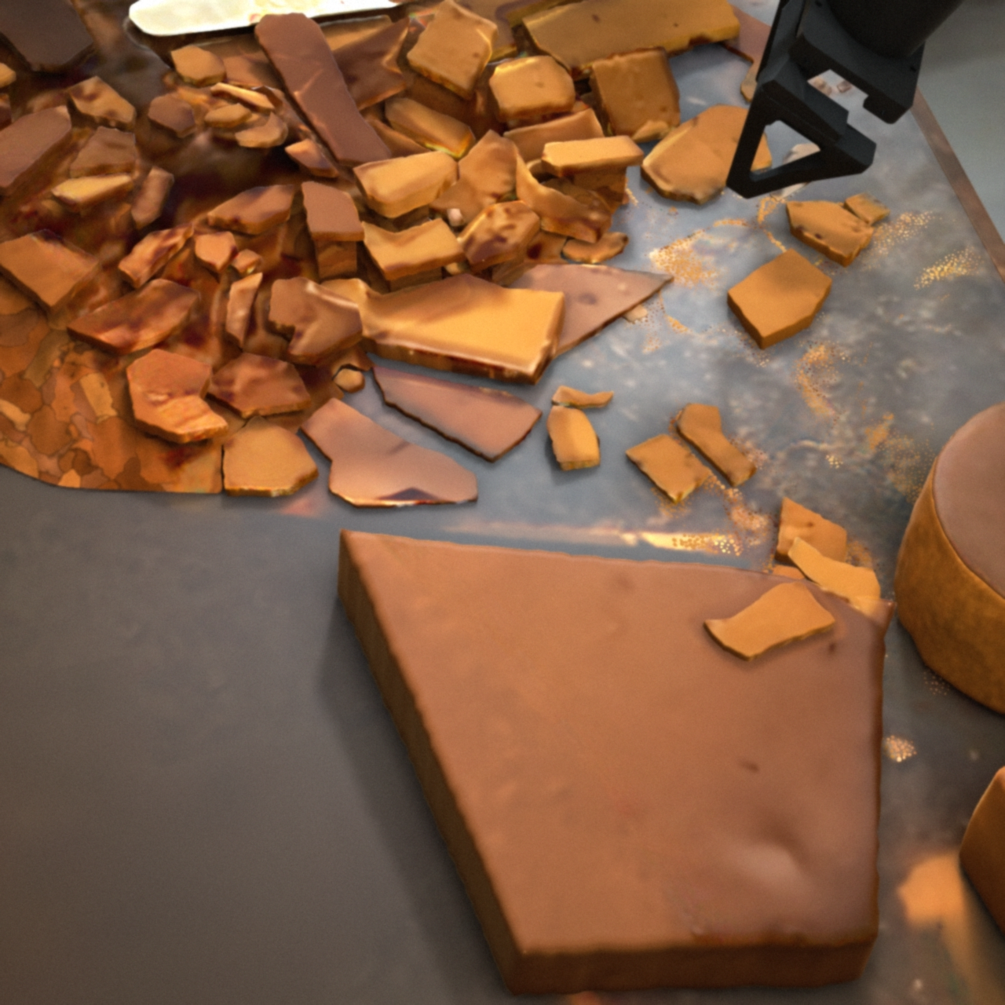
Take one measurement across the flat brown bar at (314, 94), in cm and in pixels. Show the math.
Physical size ≈ 3.0 cm
Edges: (295, 105), (343, 78)
Size in pixels = √((343 − 295)² + (105 − 78)²) = 55 px
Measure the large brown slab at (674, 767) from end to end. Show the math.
Physical size ≈ 19.9 cm
Edges: (411, 762), (881, 771)
Size in pixels = √((881 − 411)² + (771 − 762)²) = 470 px
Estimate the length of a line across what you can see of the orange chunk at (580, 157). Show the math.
Physical size ≈ 5.4 cm
Edges: (540, 161), (642, 151)
Size in pixels = √((642 − 540)² + (161 − 151)²) = 102 px
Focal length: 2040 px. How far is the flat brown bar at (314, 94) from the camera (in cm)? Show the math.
Depth = focal length × physical size ÷ size in pixels = 2040 × 3.0 ÷ 55 = 111.3 cm
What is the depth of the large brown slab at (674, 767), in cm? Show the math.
Depth = focal length × physical size ÷ size in pixels = 2040 × 19.9 ÷ 470 = 86.4 cm
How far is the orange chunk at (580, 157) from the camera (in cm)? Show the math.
Depth = focal length × physical size ÷ size in pixels = 2040 × 5.4 ÷ 102 = 108.0 cm
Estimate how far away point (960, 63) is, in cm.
240.8
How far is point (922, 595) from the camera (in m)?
0.919
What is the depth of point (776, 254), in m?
1.094
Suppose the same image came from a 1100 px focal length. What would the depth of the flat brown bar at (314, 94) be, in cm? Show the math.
Depth = focal length × physical size ÷ size in pixels = 1100 × 3.0 ÷ 55 = 60.0 cm
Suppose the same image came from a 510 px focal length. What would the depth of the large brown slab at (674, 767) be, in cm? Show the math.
Depth = focal length × physical size ÷ size in pixels = 510 × 19.9 ÷ 470 = 21.6 cm
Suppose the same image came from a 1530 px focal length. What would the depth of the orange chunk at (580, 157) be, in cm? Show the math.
Depth = focal length × physical size ÷ size in pixels = 1530 × 5.4 ÷ 102 = 81.0 cm
